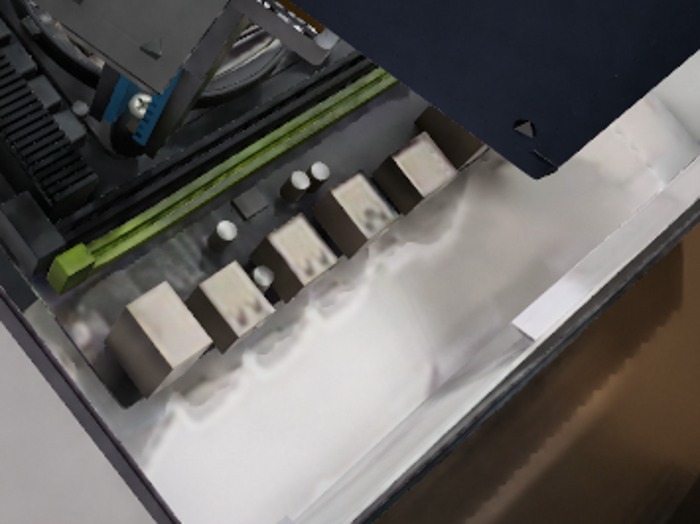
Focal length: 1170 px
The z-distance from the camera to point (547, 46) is eight inches.
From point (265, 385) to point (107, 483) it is three inches.
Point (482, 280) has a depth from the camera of fourteen inches.
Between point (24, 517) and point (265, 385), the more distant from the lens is point (265, 385).
